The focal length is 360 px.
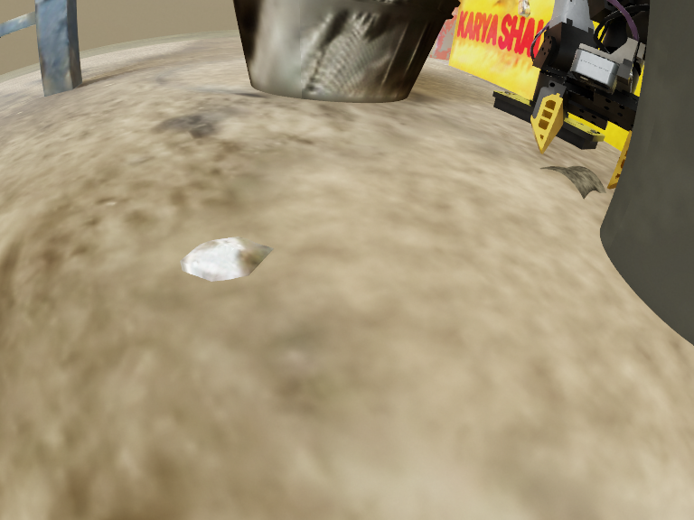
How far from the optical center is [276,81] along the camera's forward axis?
0.409 metres

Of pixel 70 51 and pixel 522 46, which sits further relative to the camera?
pixel 522 46

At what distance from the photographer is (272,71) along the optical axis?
1.312ft

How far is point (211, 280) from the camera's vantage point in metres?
0.147

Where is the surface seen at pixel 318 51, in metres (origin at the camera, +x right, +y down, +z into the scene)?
(-0.033, -0.239, 0.362)

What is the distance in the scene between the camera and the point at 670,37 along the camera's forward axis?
0.366ft

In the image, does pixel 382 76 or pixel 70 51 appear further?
pixel 70 51

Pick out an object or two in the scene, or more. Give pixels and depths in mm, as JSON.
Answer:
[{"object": "white scrap", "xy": [243, 261], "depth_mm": 156}, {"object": "blue steel post", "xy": [60, 40], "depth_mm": 441}, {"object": "dark grey sandpaper sheet", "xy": [586, 176], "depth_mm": 305}]

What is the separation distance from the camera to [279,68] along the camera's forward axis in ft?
1.281

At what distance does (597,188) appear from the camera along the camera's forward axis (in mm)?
299

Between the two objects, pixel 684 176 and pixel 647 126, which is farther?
pixel 647 126

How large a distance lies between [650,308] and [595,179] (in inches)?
7.91

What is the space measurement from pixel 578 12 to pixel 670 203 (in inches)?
16.91

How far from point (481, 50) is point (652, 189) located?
3.136 feet

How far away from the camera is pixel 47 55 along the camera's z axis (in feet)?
1.458

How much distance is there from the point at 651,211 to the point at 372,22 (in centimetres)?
33.3

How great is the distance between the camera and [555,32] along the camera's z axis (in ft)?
1.276

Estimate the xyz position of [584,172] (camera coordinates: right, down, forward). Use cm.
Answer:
(25.0, -9.2, 31.3)
